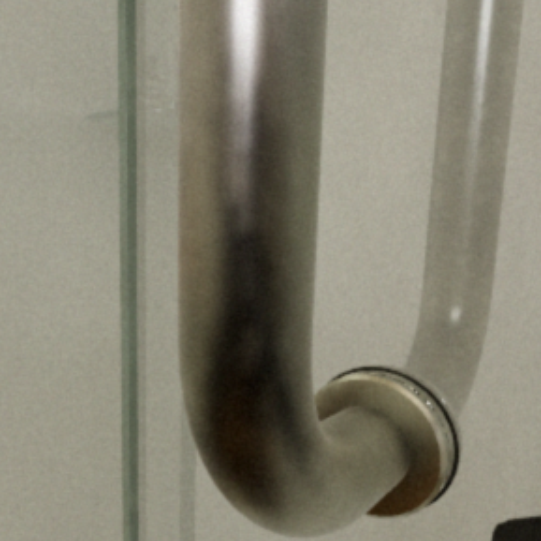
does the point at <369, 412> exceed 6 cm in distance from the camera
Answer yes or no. yes
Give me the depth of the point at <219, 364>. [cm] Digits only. 6.4
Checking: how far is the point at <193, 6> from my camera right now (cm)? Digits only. 6.4
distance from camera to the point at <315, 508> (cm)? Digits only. 7.5
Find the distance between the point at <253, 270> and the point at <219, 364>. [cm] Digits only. 1.2
